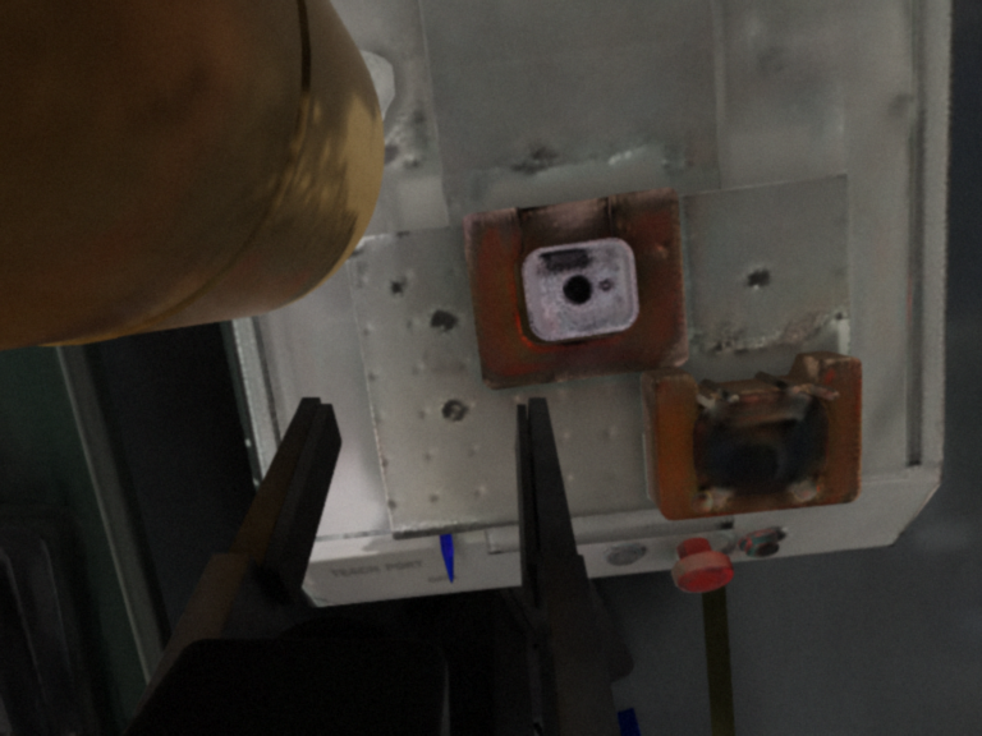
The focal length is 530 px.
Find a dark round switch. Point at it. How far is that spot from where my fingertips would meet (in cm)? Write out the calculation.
Where the fingertips would meet: at (426, 422), depth ~ 13.0 cm
Dark round switch: at (751, 542), depth ~ 30.3 cm
Ahead = object depth - fingertip depth = 30.3 - 13.0 = 17.3 cm
Right of the fingertips ~ 16.3 cm
Down from the fingertips ~ 8.6 cm
Distance = sqrt(ahead**2 + right**2 + down**2) = sqrt(17.3**2 + 16.3**2 + 8.6**2) = 25.3 cm
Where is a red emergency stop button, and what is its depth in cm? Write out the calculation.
Location: (696, 553)
Edge pixels: (674, 565), (732, 565)
Size in pixels = 732 - 674 = 58 px
Actual size ~ 3.0 cm
Depth = focal length * actual size / size in pixels = 530 * 3.0 / 58 = 27.4 cm
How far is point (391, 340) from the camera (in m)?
0.23
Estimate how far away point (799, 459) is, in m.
0.21
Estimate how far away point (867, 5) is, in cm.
24.4
